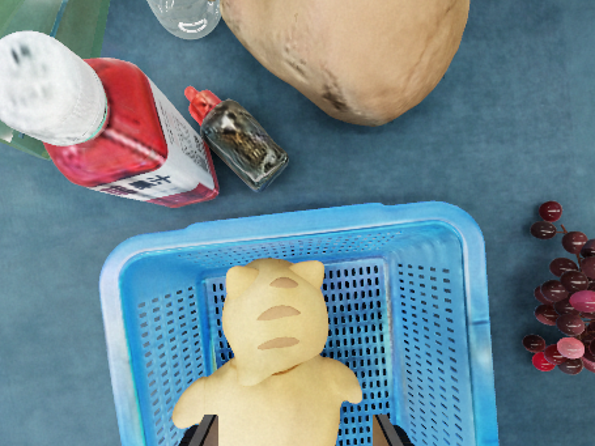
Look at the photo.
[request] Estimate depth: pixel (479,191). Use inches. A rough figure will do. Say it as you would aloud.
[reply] twelve inches
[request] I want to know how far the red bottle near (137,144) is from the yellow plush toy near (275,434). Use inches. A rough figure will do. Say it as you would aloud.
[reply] eight inches
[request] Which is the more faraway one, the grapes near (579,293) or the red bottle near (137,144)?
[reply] the grapes
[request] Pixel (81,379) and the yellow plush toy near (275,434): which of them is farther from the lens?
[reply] pixel (81,379)
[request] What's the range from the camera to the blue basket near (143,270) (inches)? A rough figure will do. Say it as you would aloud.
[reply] nine inches
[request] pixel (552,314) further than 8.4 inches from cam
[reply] yep
